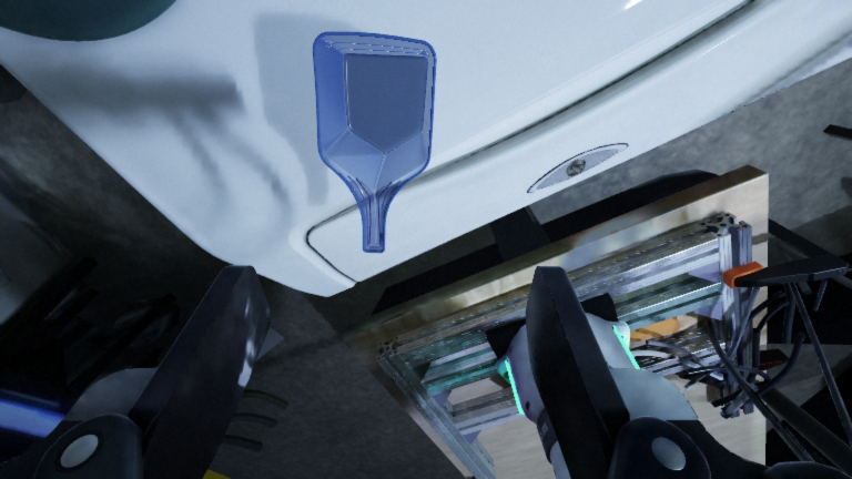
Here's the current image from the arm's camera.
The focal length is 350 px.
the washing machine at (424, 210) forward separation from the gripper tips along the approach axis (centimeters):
20.2
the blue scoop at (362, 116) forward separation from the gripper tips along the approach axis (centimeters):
17.9
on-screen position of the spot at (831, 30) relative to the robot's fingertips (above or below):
above
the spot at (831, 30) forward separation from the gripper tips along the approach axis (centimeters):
23.6
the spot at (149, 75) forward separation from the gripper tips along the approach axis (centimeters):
18.3
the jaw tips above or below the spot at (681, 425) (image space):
above
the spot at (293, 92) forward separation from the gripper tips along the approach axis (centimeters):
18.2
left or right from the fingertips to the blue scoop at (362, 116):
left
